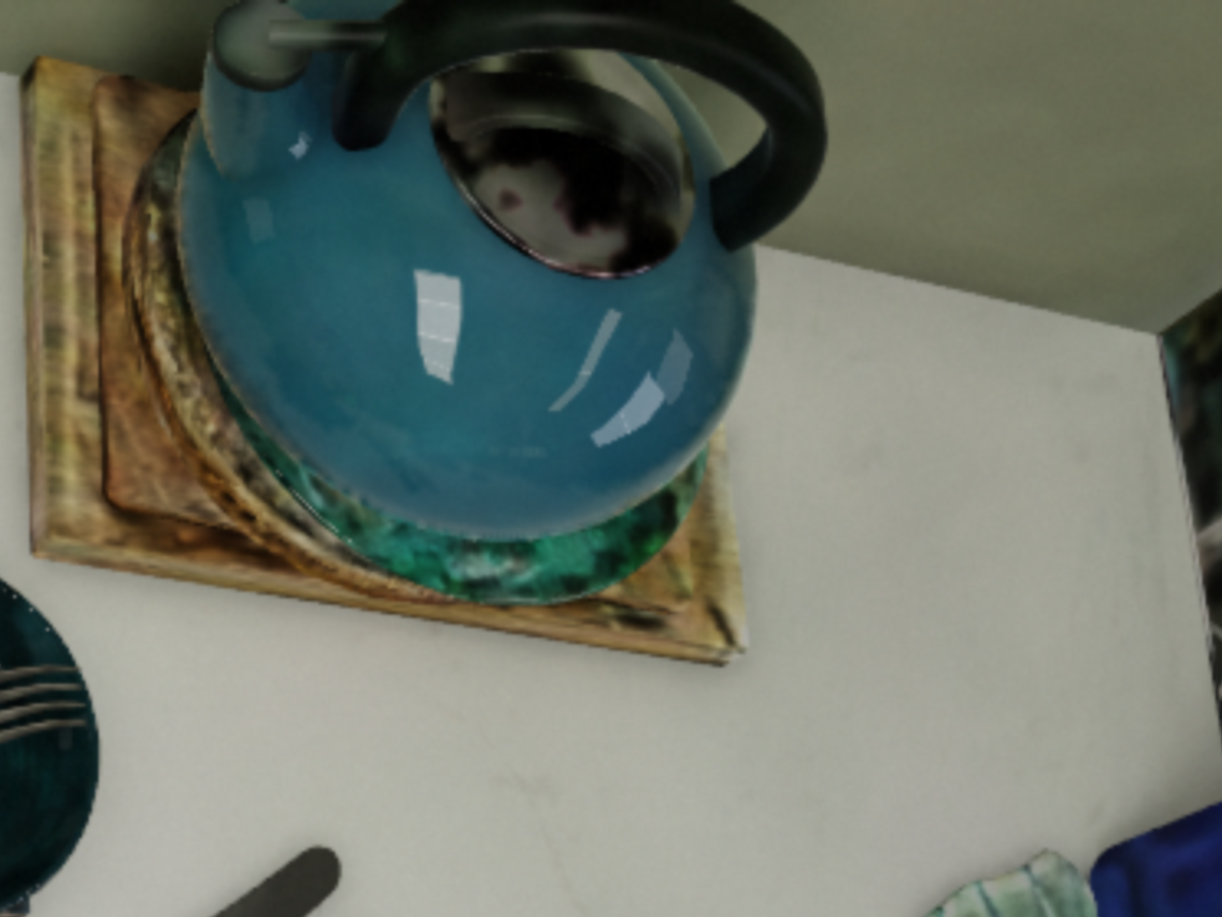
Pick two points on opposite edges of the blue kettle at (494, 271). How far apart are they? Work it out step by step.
Real span ≈ 19.3 cm
Edge pixels: (180, 271), (755, 271)
Apparent span = 755 - 180 = 575 px
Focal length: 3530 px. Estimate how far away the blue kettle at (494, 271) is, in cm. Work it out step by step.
Depth = focal length * real span / apparent span = 3530 * 19.3 / 575 = 118.5 cm
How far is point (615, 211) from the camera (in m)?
1.14
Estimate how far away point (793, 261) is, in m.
1.41
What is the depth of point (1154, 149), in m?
1.35
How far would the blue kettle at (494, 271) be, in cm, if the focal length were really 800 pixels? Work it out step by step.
Depth = focal length * real span / apparent span = 800 * 19.3 / 575 = 26.9 cm
